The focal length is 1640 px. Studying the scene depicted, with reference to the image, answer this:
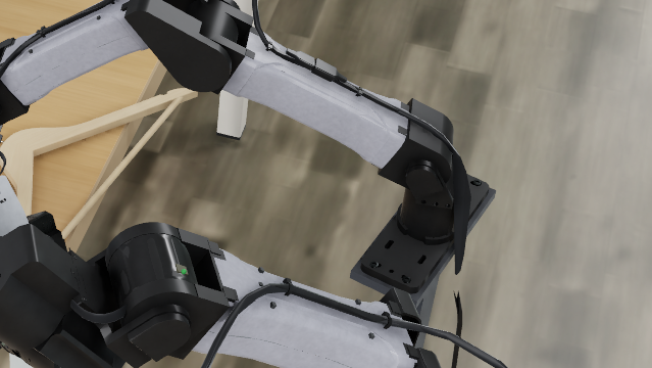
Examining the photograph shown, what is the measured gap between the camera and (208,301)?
3.622 ft

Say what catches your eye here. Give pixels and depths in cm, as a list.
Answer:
- light wooden clothes hanger [38, 142]: 215.8 cm

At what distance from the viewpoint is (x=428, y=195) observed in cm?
176.2

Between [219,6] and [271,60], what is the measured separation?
0.079 metres

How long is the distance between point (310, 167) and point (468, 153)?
0.335 m

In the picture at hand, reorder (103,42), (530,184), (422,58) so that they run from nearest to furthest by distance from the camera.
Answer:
1. (103,42)
2. (530,184)
3. (422,58)

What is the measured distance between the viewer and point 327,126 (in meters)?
1.733

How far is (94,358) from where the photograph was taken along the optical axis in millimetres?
1118

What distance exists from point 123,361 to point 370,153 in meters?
0.642

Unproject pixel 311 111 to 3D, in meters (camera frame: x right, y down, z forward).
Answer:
(-0.015, -0.075, 1.722)

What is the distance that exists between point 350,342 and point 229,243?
1.953 meters

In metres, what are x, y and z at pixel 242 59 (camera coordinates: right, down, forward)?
(-0.085, -0.127, 1.674)

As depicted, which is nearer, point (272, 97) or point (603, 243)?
point (272, 97)

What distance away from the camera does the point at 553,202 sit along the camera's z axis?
3325mm

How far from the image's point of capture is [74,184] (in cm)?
212.9

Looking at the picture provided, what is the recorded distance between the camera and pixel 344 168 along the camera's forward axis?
10.931 feet

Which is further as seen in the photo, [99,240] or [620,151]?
[620,151]

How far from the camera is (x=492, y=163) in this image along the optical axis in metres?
3.392
